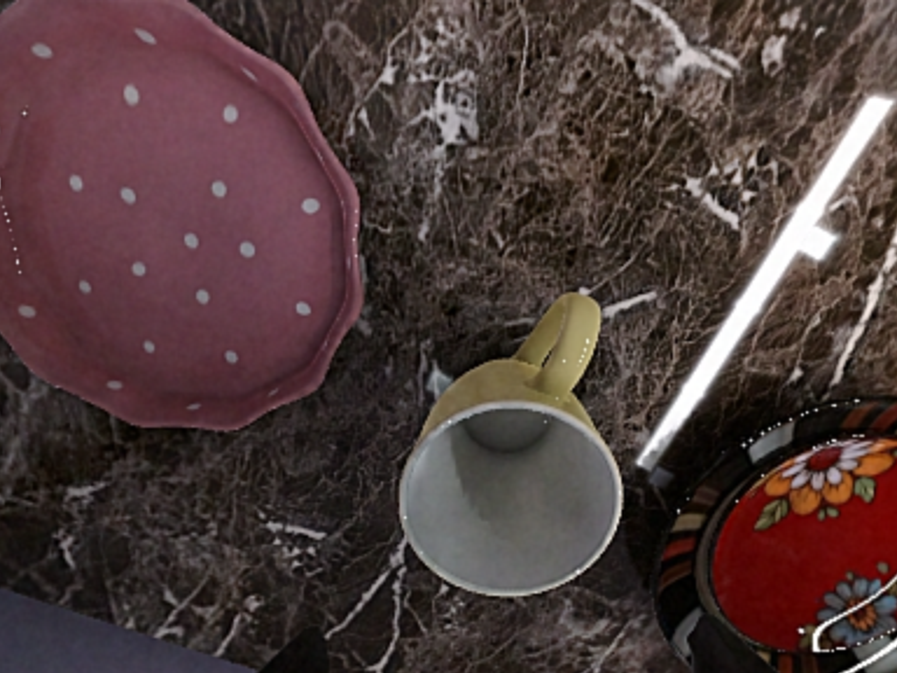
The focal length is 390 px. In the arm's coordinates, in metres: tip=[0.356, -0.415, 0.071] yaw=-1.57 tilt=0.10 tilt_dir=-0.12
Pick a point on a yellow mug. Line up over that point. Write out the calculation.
Yellow mug: at (529, 491)
Where the gripper would land: (502, 407)
Offset right in the image ≈ 0.013 m
Offset up in the image ≈ -0.035 m
Image right, in the arm's axes = (cos(yaw), sin(yaw)) = (cos(-1.57), sin(-1.57)) = (0.001, -1.000)
Image up, in the arm's axes = (-sin(yaw), cos(yaw)) = (1.000, 0.001)
Move = offset right * image right + offset up * image up = 0.013 * (0.001, -1.000) + (-0.035) * (1.000, 0.001) = (-0.035, -0.013) m
Target = tip + move = (0.356, -0.415) + (-0.035, -0.013) = (0.321, -0.428) m
Length of the move = sqrt((-0.035)^2 + (-0.013)^2) = 0.037 m
Lined up before the move (within 0.02 m)? 0.037 >= 0.02, so no
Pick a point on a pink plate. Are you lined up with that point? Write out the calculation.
Pink plate: at (241, 276)
Where the gripper would land: (502, 407)
Offset right in the image ≈ -0.135 m
Offset up in the image ≈ 0.078 m
Image right, in the arm's axes = (cos(yaw), sin(yaw)) = (cos(-1.57), sin(-1.57)) = (0.001, -1.000)
Image up, in the arm's axes = (-sin(yaw), cos(yaw)) = (1.000, 0.001)
Move = offset right * image right + offset up * image up = -0.135 * (0.001, -1.000) + 0.078 * (1.000, 0.001) = (0.078, 0.135) m
Target = tip + move = (0.356, -0.415) + (0.078, 0.135) = (0.434, -0.280) m
Length of the move = sqrt(0.078^2 + 0.135^2) = 0.156 m
Lined up (within 0.02 m)? 0.156 >= 0.02, so no
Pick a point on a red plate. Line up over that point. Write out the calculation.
Red plate: at (879, 526)
Where the gripper would land: (502, 407)
Offset right in the image ≈ 0.236 m
Offset up in the image ≈ -0.085 m
Image right, in the arm's axes = (cos(yaw), sin(yaw)) = (cos(-1.57), sin(-1.57)) = (0.001, -1.000)
Image up, in the arm's axes = (-sin(yaw), cos(yaw)) = (1.000, 0.001)
Move = offset right * image right + offset up * image up = 0.236 * (0.001, -1.000) + (-0.085) * (1.000, 0.001) = (-0.085, -0.236) m
Target = tip + move = (0.356, -0.415) + (-0.085, -0.236) = (0.271, -0.651) m
Length of the move = sqrt((-0.085)^2 + (-0.236)^2) = 0.251 m
Lined up before the move (within 0.02 m)? 0.251 >= 0.02, so no
